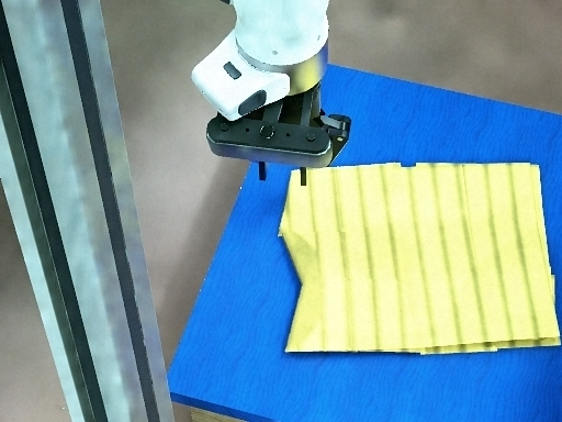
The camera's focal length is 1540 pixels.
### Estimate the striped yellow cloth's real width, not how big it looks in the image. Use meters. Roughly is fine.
0.3

